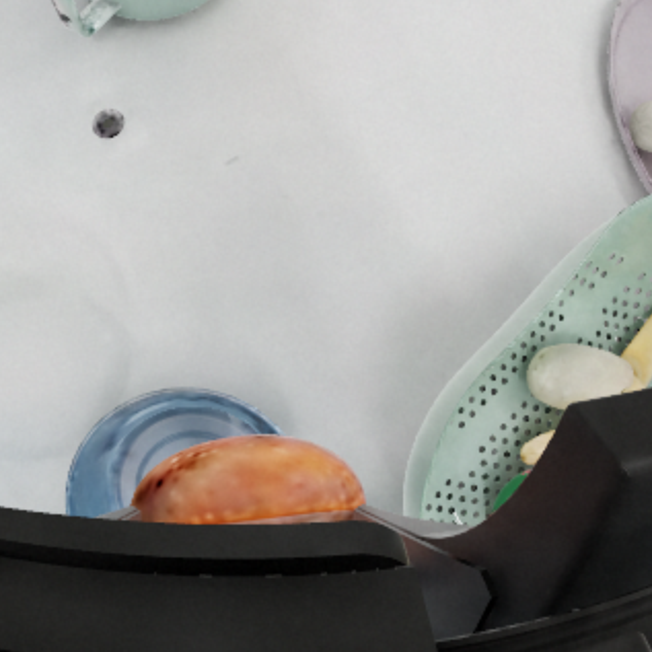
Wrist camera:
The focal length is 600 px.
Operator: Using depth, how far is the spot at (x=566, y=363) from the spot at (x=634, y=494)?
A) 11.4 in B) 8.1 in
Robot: A)
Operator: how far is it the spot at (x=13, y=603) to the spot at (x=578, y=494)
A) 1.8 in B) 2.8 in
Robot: A)
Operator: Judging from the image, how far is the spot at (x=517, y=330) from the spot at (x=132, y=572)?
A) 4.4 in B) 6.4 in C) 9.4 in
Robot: C)
